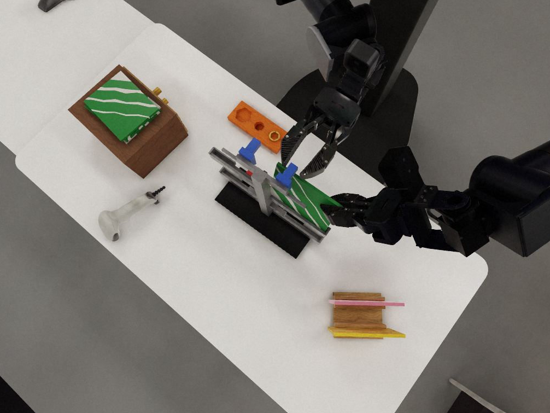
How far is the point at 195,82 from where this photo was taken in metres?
1.04

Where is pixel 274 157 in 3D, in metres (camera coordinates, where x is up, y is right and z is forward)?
(0.136, -0.002, 0.975)

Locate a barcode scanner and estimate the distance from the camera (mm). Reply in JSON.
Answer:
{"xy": [111, 225], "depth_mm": 864}

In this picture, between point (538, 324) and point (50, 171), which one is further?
point (538, 324)

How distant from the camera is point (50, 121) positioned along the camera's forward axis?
1.07 metres

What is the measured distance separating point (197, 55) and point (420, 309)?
3.117 feet

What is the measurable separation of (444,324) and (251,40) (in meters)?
1.71

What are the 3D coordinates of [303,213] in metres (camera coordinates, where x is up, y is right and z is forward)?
(-0.015, 0.062, 0.753)

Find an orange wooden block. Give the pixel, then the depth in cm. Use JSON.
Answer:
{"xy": [258, 121], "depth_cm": 98.1}

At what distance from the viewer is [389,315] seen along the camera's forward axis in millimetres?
870

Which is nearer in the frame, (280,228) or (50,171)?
(280,228)

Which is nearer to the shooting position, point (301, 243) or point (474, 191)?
point (474, 191)

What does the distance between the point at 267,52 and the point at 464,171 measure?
120.6cm

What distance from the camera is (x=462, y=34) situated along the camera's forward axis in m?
1.91

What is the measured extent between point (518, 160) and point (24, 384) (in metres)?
2.01

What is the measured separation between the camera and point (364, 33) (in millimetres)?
668

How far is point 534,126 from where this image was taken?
1.77m

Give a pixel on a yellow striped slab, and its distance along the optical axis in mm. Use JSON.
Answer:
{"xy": [365, 332], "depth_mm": 750}

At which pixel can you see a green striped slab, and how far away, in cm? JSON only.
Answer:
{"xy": [106, 102], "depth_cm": 86.8}

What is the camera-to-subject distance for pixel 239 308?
88.5cm

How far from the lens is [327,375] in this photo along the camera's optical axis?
843 mm
